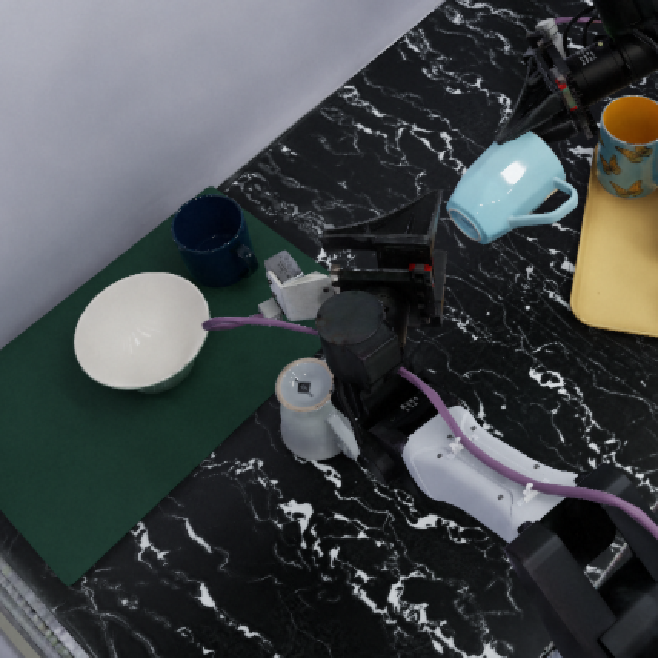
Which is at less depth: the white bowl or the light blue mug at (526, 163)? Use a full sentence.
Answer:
Of the white bowl and the light blue mug at (526, 163), the camera is closer to the light blue mug.
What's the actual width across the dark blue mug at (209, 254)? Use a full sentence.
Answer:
The dark blue mug at (209, 254) is approximately 0.1 m in width.
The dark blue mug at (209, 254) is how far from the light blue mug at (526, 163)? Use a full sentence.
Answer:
A straight line from the light blue mug at (526, 163) to the dark blue mug at (209, 254) would be 0.4 m long.
